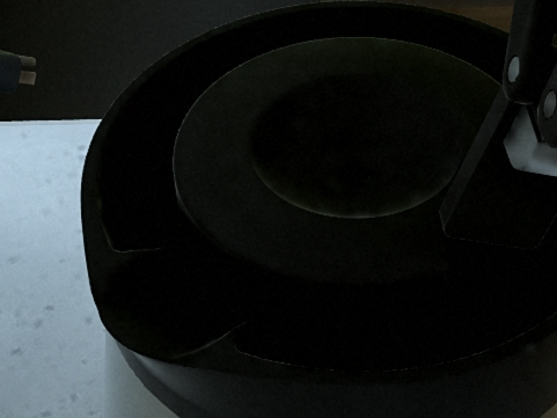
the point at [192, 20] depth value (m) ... 1.316
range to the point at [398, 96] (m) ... 0.363
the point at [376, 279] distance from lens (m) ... 0.319
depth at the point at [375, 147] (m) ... 0.359
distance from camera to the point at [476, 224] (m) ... 0.301
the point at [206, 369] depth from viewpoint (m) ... 0.311
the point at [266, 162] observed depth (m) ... 0.349
